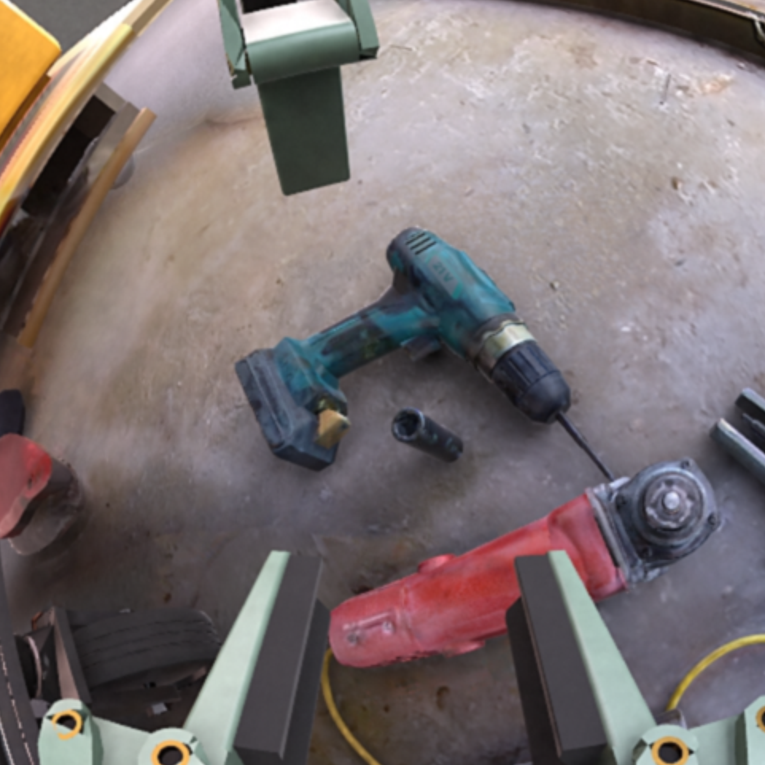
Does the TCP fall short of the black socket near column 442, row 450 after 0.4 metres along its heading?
no
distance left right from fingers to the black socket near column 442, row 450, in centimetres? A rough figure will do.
I'd say 2 centimetres right.
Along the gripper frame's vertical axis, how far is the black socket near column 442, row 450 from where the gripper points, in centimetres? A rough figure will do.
You'd move 7 centimetres down.
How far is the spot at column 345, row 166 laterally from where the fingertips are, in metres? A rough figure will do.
Around 0.02 metres left.
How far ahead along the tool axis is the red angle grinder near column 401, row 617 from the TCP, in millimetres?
About 122 millimetres.
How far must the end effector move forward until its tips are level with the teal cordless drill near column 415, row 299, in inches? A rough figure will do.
11 inches from the fingertips.
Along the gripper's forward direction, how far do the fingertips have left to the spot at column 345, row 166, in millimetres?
That'd be 74 millimetres.
